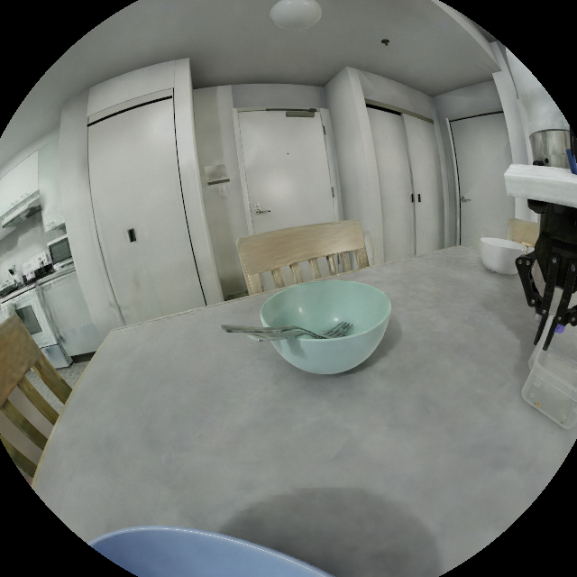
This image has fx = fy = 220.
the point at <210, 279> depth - 163.2 centimeters
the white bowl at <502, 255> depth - 37.6 centimeters
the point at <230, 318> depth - 40.8 centimeters
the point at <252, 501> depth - 11.2 centimeters
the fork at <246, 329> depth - 17.6 centimeters
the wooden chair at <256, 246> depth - 54.7 centimeters
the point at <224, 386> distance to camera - 24.2 centimeters
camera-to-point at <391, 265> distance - 58.1 centimeters
